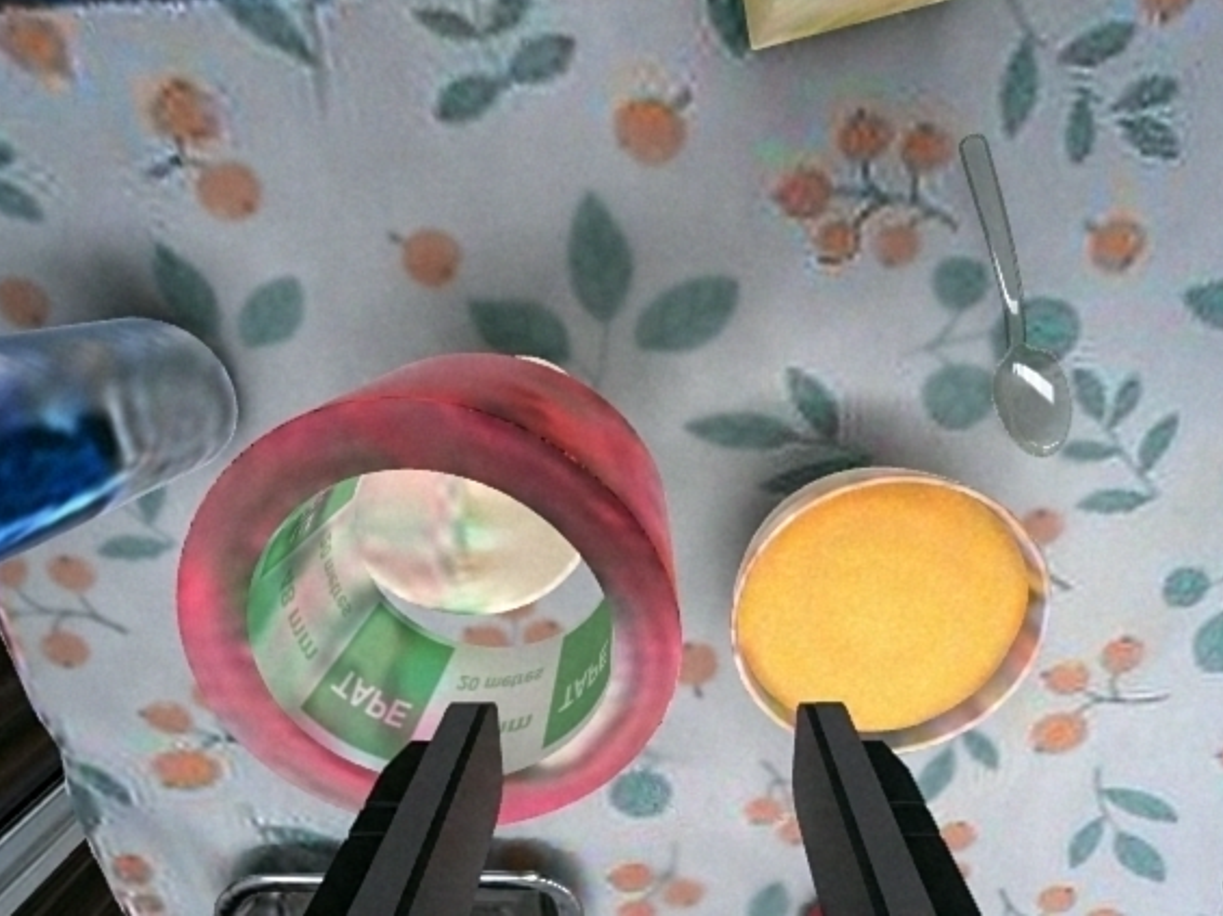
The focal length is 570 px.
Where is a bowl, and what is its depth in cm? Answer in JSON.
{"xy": [827, 488], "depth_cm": 20.0}
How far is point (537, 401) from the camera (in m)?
0.127
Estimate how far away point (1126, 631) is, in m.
0.272
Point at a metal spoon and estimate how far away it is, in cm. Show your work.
Pixel: (1037, 406)
Opposite edges: (966, 136), (1046, 456)
Apparent size = √((1046 − 966)² + (456 − 136)²) = 330 px
Physical size ≈ 13.4 cm
Depth = focal length × physical size / apparent size = 570 × 13.4 / 330 = 23.1 cm
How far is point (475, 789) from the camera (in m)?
0.084
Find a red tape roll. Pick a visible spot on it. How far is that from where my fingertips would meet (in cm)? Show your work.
Where the fingertips would meet: at (646, 764), depth ≈ 9.3 cm
Red tape roll: at (241, 587), depth ≈ 11.9 cm
Ahead = object depth − fingertip depth = 11.9 − 9.3 = 2.6 cm
Right of the fingertips ≈ -8.4 cm
Down from the fingertips ≈ -2.0 cm
Total distance = √(ahead² + right² + down²) = √(2.6² + (-8.4)² + (-2.0)²) = 9.0 cm
